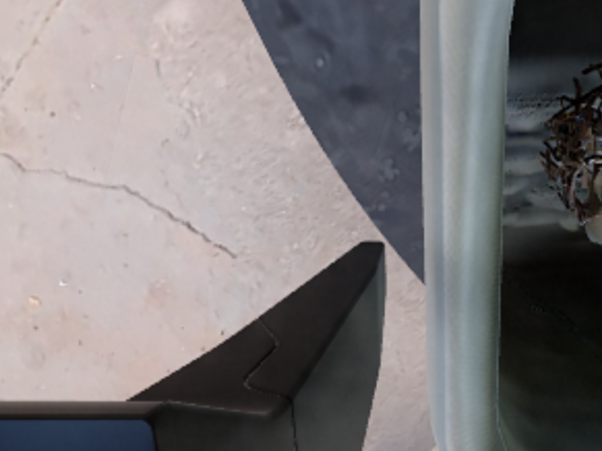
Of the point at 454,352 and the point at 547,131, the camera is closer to the point at 454,352.
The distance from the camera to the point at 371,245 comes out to 4.1 inches.
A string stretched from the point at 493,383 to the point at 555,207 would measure 5.6 inches.
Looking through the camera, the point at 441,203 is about 4.1 inches away.
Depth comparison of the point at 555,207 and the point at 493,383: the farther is the point at 555,207.
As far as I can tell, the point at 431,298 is 4.6 inches from the camera.
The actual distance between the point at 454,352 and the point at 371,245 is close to 1.1 inches.
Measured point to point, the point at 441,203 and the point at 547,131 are 5.9 inches apart.
